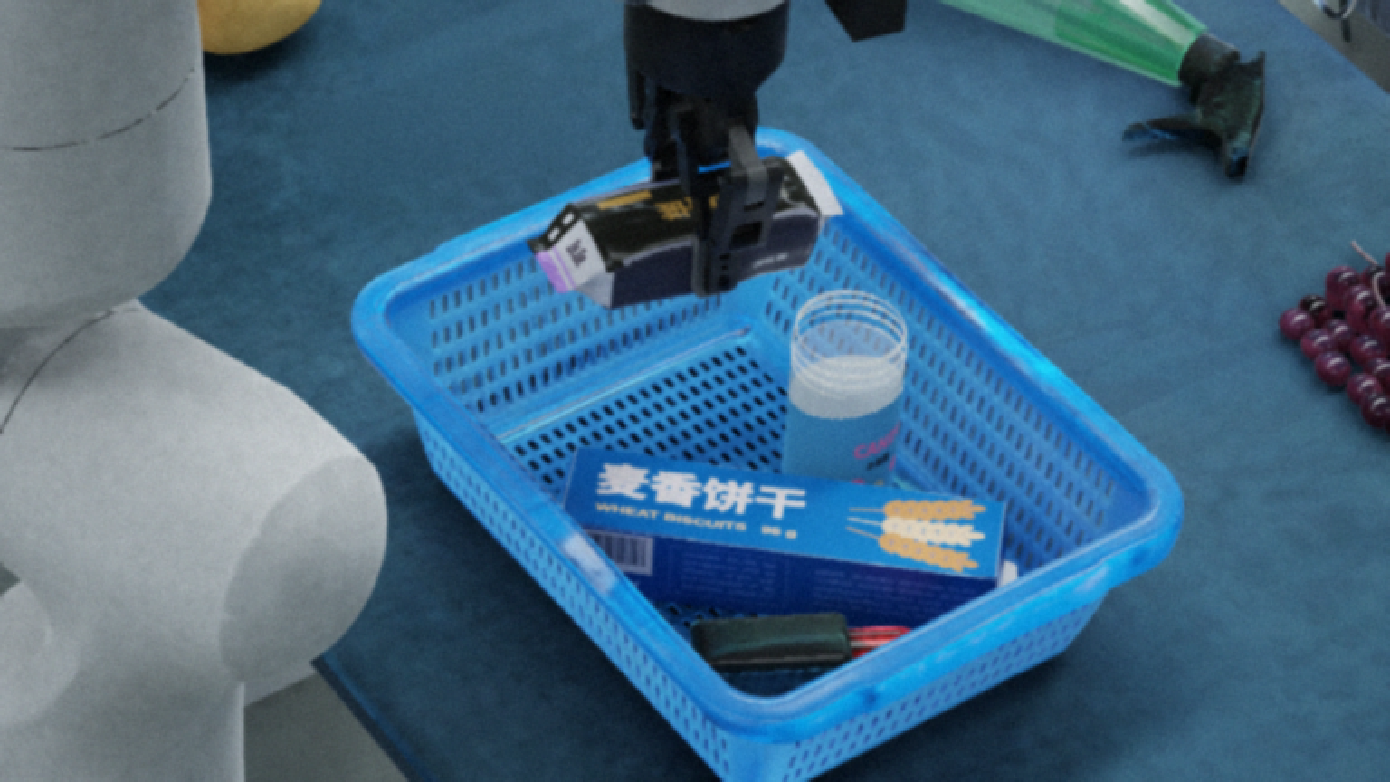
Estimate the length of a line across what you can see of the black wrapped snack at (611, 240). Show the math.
Actual size ≈ 5.7 cm
Edges: (602, 192), (625, 307)
Size in the image = √((625 − 602)² + (307 − 192)²) = 117 px
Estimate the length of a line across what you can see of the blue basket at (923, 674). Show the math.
Actual size ≈ 25.4 cm
Edges: (564, 611), (939, 259)
Size in the image = √((939 − 564)² + (611 − 259)²) = 514 px
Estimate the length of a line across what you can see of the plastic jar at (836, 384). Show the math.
Actual size ≈ 5.4 cm
Edges: (789, 380), (902, 391)
Size in the image = √((902 − 789)² + (391 − 380)²) = 114 px
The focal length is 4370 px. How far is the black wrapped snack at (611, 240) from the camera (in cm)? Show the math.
Distance from the camera = focal length × actual size ÷ size in the image = 4370 × 5.7 ÷ 117 = 212.9 cm
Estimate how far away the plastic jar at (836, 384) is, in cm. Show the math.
Distance from the camera = focal length × actual size ÷ size in the image = 4370 × 5.4 ÷ 114 = 207.0 cm
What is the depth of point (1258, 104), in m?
2.34
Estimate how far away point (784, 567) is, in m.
2.05
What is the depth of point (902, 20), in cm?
196.3
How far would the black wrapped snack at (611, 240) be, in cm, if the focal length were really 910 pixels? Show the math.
Distance from the camera = focal length × actual size ÷ size in the image = 910 × 5.7 ÷ 117 = 44.3 cm
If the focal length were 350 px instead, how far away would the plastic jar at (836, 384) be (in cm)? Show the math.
Distance from the camera = focal length × actual size ÷ size in the image = 350 × 5.4 ÷ 114 = 16.6 cm
